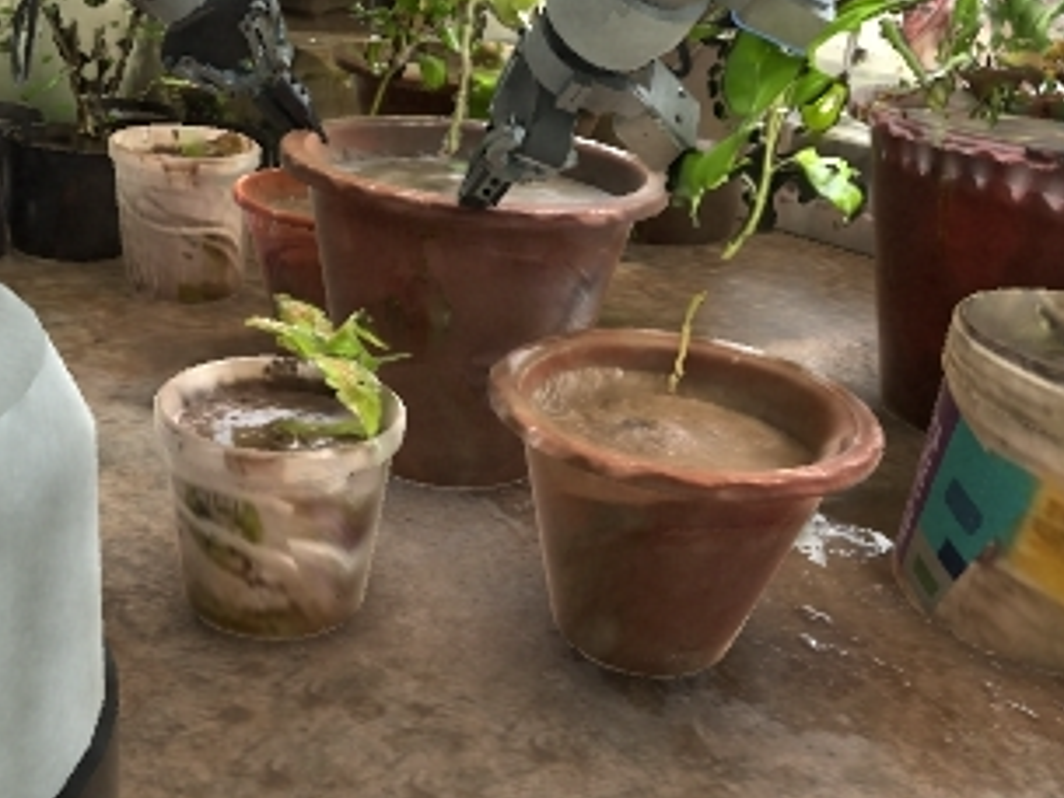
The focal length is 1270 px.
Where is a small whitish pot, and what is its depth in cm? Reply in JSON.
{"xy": [288, 568], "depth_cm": 69.2}
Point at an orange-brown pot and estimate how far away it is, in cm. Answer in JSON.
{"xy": [638, 432], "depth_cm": 73.1}
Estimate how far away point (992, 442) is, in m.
0.754
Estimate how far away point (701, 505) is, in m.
0.634
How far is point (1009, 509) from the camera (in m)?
0.753
